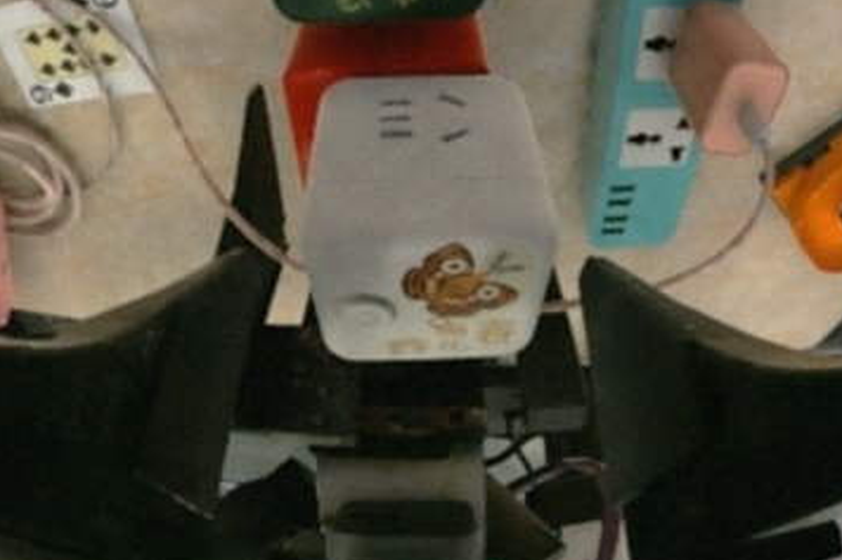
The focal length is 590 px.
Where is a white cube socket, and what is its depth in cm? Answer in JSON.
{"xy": [462, 180], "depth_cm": 12.7}
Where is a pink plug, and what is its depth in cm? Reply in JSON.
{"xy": [727, 109], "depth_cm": 17.9}
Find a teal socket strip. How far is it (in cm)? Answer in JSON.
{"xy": [630, 88], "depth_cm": 22.7}
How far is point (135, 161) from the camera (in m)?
0.308
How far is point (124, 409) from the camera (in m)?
0.083
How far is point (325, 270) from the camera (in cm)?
12.6
